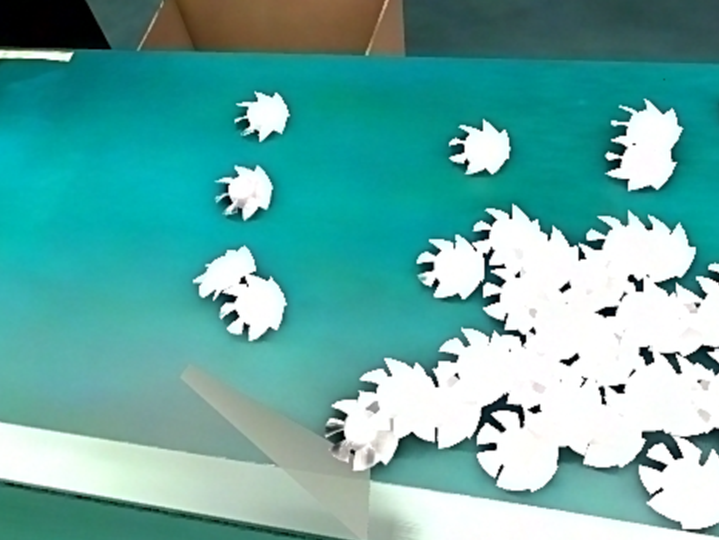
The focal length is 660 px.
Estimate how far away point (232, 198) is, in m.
0.50
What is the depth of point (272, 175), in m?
0.52
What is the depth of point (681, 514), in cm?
34.2
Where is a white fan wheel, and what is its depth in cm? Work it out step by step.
Position in the image: (667, 408)
Endpoints: (629, 421), (669, 362)
Span in the image = sqrt((669 - 629)^2 + (421 - 362)^2) = 71 px
Real span ≈ 4.1 cm
Depth = focal length * real span / span in the image = 660 * 4.1 / 71 = 38.1 cm
